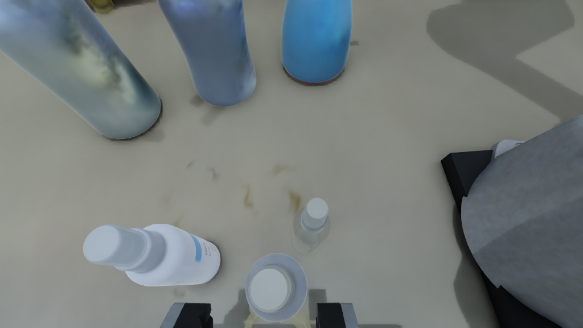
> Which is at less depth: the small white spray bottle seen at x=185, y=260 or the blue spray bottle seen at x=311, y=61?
The small white spray bottle.
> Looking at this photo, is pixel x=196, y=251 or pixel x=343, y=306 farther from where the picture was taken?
Pixel x=196, y=251.
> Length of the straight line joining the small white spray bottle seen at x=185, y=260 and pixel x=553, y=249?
0.238 meters.
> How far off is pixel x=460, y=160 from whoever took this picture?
0.253 meters.
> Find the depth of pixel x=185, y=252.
0.157 meters.
